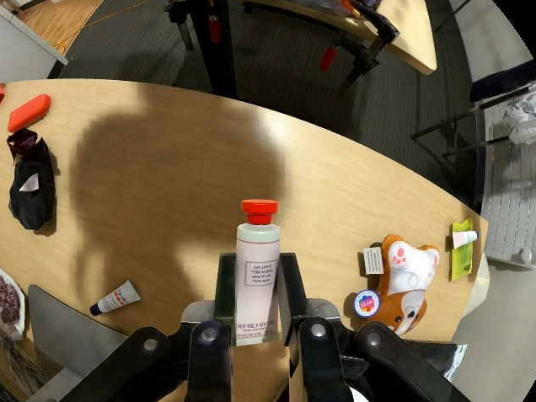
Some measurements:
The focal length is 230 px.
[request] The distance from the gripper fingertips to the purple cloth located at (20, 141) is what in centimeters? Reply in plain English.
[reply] That's about 35.2 centimeters.
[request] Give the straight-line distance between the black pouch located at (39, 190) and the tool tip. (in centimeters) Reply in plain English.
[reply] approx 32.5 centimeters
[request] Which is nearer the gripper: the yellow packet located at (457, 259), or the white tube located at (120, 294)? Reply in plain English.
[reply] It's the white tube.
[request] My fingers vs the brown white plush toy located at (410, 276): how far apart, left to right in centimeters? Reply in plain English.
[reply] 17.7 centimeters to the right, approximately.
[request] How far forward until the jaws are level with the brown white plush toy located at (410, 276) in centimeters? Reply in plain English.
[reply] Still 5.9 centimeters.
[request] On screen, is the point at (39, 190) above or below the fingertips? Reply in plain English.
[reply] In the shot, the point at (39, 190) is above the fingertips.
